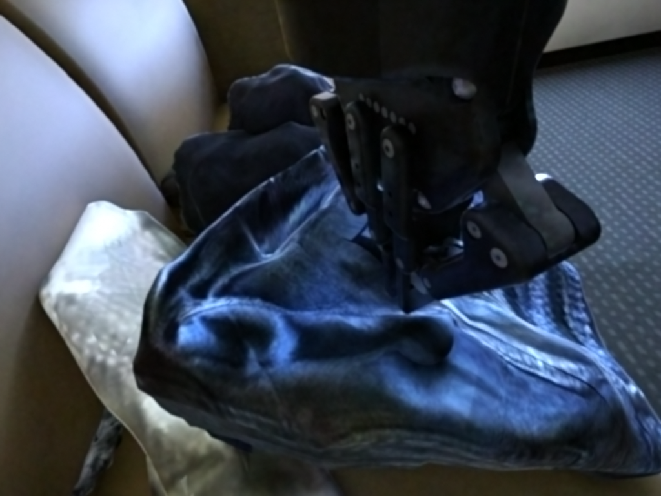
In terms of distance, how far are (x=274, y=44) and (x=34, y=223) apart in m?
0.87

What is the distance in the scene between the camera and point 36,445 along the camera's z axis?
294mm

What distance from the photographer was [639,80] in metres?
1.52

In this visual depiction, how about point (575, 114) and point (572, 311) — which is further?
point (575, 114)

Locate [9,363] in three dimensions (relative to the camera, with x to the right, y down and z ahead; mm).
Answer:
(-254, 91, 287)

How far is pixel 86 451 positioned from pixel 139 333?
13.2 centimetres

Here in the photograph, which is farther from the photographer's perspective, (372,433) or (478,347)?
(478,347)

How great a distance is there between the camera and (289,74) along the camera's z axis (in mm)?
445

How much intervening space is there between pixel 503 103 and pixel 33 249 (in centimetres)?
40.3

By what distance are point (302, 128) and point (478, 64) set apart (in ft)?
1.23

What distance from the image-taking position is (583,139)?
50.99 inches

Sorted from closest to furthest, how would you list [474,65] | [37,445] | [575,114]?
[474,65] → [37,445] → [575,114]

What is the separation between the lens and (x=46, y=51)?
461 mm

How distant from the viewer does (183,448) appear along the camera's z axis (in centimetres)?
26.9

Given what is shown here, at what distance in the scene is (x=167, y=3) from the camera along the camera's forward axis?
0.76m

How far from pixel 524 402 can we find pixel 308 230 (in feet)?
0.47

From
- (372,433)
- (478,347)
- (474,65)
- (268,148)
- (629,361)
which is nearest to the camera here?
(474,65)

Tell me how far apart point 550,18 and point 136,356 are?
190 millimetres

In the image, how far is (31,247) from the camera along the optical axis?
333 millimetres

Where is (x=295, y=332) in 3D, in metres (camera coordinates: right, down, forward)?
(-0.017, 0.041, 0.175)

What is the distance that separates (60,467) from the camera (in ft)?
1.03

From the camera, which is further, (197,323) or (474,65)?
(197,323)

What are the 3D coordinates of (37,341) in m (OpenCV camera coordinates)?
(-0.253, 0.081, 0.314)
